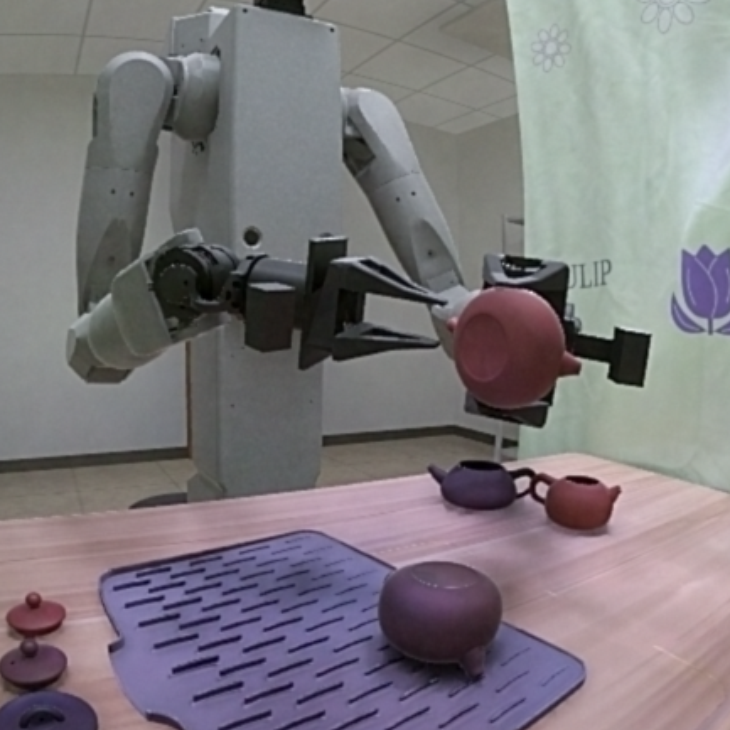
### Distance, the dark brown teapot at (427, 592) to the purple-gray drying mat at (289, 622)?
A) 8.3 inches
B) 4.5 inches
B

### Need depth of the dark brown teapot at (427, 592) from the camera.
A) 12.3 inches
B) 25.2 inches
A

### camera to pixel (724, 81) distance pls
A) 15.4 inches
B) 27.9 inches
B

